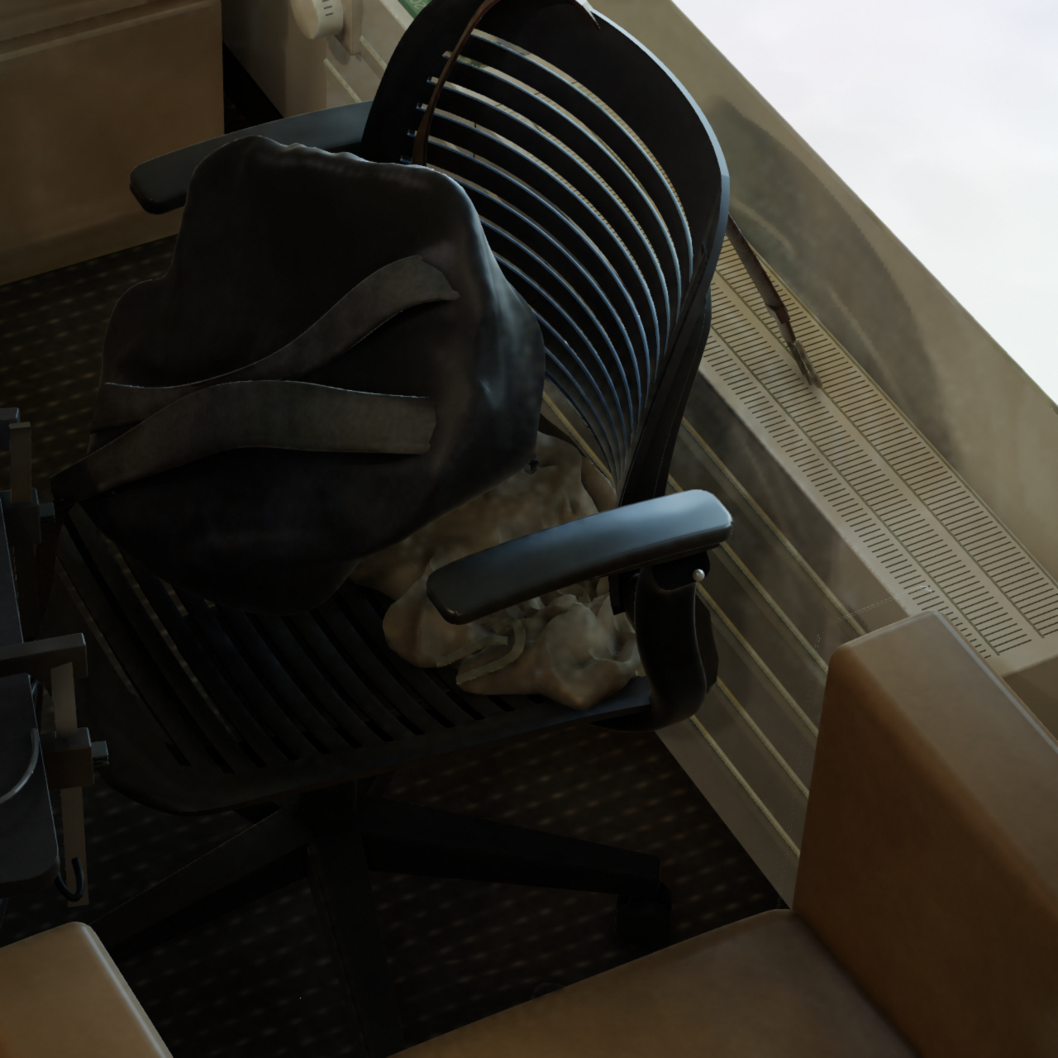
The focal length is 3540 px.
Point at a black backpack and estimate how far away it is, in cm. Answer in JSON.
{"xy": [331, 286], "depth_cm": 264.5}
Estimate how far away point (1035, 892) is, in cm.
239.5
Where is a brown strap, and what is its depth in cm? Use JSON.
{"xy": [738, 245], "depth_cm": 280.9}
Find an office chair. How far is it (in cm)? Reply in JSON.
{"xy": [316, 723], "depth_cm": 277.3}
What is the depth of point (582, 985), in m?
2.67
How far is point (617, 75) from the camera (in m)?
2.73
